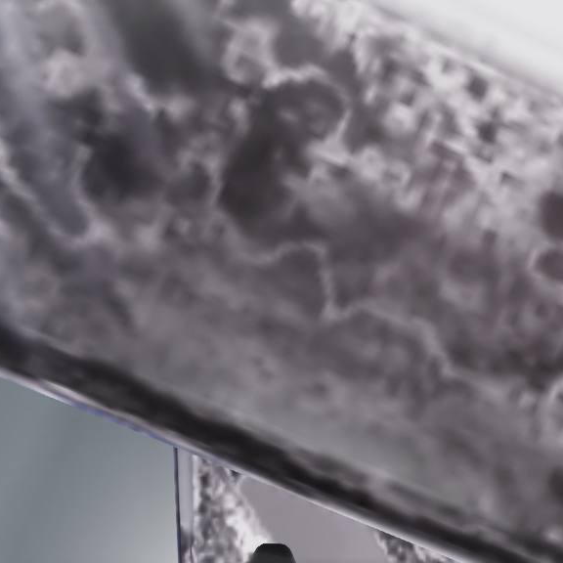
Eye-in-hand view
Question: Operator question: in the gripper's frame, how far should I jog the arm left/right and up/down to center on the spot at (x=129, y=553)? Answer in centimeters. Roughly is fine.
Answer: left 8 centimeters; down 17 centimeters

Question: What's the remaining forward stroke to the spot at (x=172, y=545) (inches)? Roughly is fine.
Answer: about 8 inches

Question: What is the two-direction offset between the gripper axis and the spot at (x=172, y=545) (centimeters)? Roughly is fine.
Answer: left 6 centimeters; down 17 centimeters

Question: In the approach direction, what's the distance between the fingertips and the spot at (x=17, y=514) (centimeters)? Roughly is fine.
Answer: about 20 centimeters

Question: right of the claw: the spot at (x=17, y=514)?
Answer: no

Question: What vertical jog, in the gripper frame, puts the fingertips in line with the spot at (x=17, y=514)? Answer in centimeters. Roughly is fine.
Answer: down 16 centimeters

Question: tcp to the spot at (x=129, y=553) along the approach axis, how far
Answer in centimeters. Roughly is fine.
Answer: about 19 centimeters

